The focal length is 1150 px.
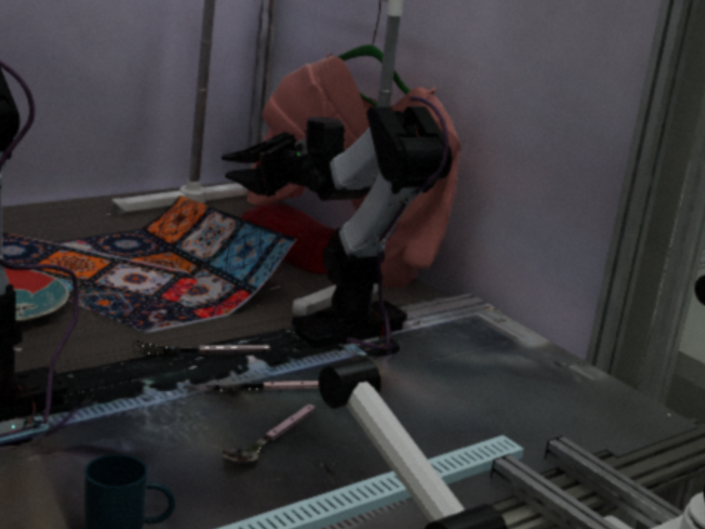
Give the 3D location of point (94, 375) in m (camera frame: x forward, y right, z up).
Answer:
(1.688, -0.377, -0.162)

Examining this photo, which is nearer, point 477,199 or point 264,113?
point 477,199

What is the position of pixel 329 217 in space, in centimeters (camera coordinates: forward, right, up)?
(247.2, -4.9, 10.2)

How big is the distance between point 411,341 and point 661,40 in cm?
62.3

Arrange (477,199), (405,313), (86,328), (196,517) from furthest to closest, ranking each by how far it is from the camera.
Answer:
(477,199), (405,313), (86,328), (196,517)

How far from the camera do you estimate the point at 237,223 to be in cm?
212.4

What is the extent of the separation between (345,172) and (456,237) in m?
0.387

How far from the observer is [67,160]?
94.03 inches

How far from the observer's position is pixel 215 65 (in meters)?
2.520

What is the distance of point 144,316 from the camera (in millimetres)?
1892

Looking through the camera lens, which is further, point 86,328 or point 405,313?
point 405,313

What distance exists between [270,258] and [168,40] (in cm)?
67.1

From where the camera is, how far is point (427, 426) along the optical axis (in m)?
1.653

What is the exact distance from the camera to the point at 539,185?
6.471 ft

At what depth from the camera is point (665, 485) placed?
1.619 meters

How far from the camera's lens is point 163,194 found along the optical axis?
2.398 metres

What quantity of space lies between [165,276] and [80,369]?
0.384m

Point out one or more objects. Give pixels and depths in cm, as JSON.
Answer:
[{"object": "patterned placemat", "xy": [105, 277], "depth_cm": 202.0}, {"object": "fork", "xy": [225, 348], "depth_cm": 179.1}, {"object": "spoon", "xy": [305, 411], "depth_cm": 163.7}, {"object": "knife", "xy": [264, 386], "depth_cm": 169.8}]
